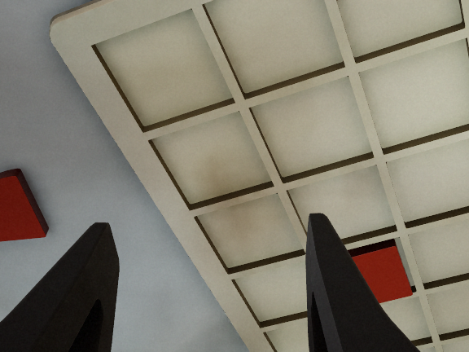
Does the TCP fall short of pixel 431,175 after 0.8 inches along its heading? (yes/no) yes
How big is the gap between the gripper tips and the red quarter round tile at 3,197? 3 inches
how much to nudge the hand left or right for pixel 431,175 2 inches right
Give me the fingertip distance to pixel 389,165. 3 inches
